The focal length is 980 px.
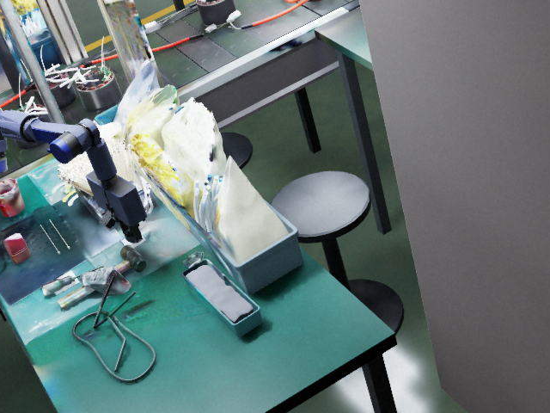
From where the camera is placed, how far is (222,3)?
3.068 m

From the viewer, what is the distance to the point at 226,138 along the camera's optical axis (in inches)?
159.45

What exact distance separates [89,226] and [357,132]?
1061mm

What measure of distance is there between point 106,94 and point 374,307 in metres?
1.045

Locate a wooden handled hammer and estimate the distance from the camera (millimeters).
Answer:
[132,258], 2217 millimeters

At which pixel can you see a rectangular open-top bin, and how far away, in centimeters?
(288, 254), 206.7 centimeters

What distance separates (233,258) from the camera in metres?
2.079

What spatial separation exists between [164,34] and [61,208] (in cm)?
88.7

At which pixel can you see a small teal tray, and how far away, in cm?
(248,323), 196.6 cm

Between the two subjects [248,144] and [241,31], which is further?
[248,144]

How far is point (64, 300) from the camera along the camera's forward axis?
2.172 m

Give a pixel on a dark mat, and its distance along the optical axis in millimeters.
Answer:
[81,235], 2385 millimeters

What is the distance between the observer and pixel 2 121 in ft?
7.148

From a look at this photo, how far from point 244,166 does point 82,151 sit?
1.888 metres

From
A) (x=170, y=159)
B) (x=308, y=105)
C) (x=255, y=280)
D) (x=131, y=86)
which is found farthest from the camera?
(x=308, y=105)

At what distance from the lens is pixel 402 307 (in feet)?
9.989

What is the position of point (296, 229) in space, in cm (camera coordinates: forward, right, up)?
(205.4, 4.4, -4.8)

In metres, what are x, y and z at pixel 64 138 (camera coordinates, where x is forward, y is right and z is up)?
(2.011, -0.434, 0.139)

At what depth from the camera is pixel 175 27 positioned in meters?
3.188

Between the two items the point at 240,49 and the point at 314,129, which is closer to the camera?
the point at 240,49

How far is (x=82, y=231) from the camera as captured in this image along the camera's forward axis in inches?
94.33
